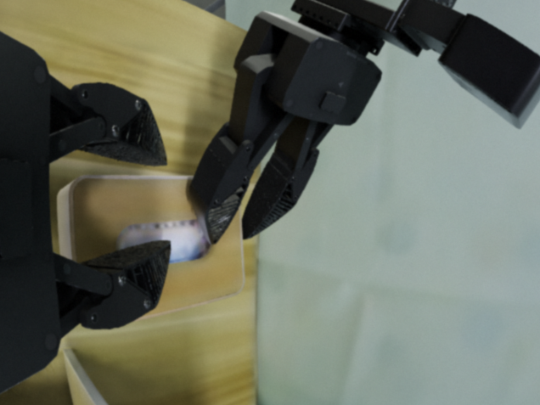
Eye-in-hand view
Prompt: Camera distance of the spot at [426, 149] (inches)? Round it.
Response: 11

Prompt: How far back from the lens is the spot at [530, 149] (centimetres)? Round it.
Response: 21

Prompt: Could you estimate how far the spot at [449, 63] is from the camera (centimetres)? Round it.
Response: 12

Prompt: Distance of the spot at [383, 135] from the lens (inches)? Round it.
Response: 13

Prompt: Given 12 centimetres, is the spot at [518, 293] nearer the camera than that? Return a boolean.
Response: False

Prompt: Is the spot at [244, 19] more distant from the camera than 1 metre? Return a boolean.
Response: False

